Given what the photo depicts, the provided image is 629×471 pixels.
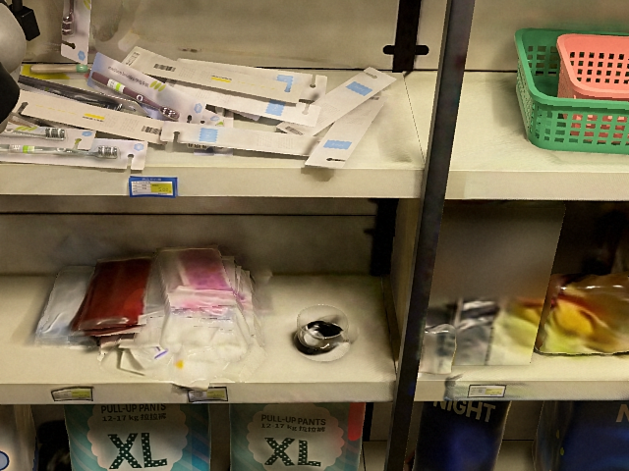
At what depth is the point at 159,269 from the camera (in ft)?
5.785

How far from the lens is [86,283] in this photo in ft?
5.948

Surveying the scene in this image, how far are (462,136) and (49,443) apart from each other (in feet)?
3.942

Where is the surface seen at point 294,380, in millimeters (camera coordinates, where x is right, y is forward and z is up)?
(-34, 1670, -243)

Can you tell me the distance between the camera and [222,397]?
1.675 meters

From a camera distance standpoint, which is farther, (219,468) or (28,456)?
(219,468)

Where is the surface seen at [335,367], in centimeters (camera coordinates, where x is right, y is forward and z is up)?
(3.6, 170.1, -22.6)

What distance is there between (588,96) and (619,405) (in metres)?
0.690

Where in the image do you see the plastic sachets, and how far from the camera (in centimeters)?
[185,363], 165.1 centimeters

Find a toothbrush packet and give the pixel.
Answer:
[288, 142]

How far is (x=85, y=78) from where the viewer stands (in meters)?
1.582

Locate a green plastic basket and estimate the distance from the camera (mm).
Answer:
[553,135], 1453 mm

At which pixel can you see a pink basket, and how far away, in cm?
[610,90], 142.7 cm

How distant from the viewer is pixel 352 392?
1.690m

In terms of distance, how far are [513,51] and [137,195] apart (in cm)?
67.5

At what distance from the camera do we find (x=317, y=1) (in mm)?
1576

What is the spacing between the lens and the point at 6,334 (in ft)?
5.671

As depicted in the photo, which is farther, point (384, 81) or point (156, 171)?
point (384, 81)

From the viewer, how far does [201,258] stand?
1.773m

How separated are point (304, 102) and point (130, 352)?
509 millimetres

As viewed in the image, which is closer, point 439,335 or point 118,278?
point 439,335
